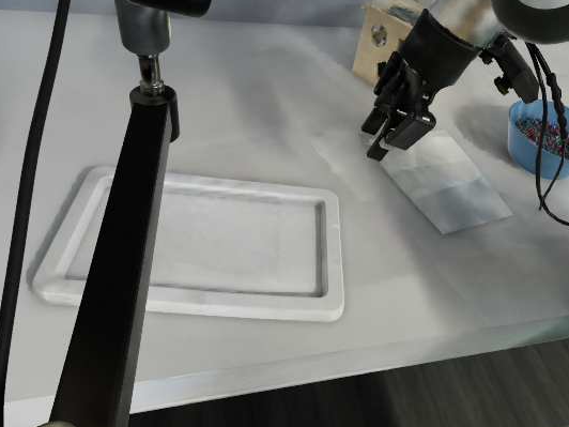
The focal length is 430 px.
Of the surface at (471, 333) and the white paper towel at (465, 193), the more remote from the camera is the white paper towel at (465, 193).
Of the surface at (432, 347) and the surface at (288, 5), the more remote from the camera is the surface at (288, 5).
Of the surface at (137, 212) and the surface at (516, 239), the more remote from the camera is the surface at (516, 239).
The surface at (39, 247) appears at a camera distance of 52.4 cm.
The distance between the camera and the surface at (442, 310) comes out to 51.3 cm.
